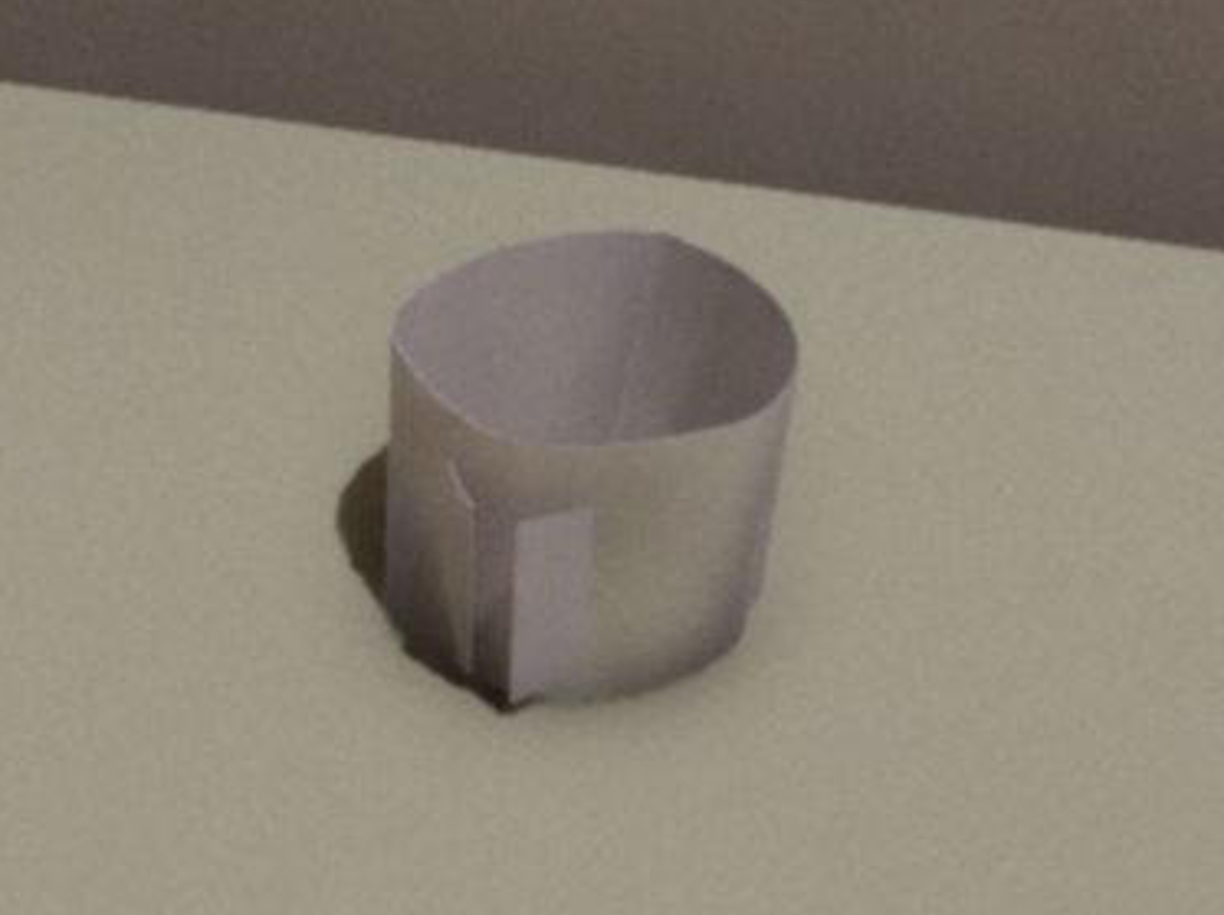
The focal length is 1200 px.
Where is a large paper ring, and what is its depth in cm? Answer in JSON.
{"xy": [506, 467], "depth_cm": 13.2}
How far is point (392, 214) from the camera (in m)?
0.255
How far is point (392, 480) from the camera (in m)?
0.153
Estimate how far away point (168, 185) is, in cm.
25.5
